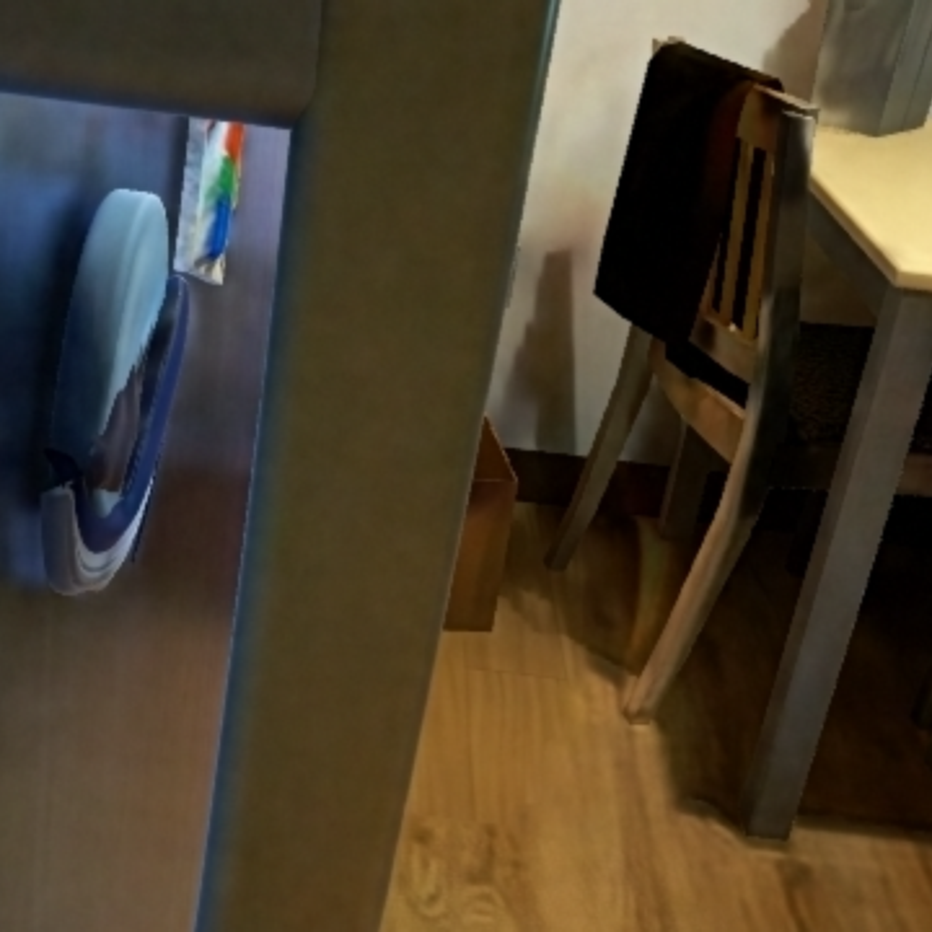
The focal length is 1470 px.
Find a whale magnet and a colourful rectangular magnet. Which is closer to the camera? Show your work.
Whale magnet: at (125, 242), depth ≈ 23.4 cm
Colourful rectangular magnet: at (198, 244), depth ≈ 34.5 cm
Depths: 23.4 < 34.5
Answer: whale magnet
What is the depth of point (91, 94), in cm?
11.1
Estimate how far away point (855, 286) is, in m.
1.774
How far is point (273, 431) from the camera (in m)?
0.121
